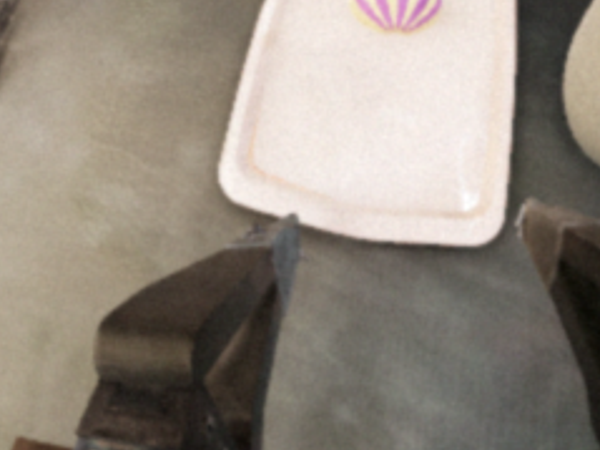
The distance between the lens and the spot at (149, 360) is 3.2 inches.
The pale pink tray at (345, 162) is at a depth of 10.2 inches.
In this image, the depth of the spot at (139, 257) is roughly 10.1 inches.
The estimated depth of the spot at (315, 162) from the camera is 10.2 inches.
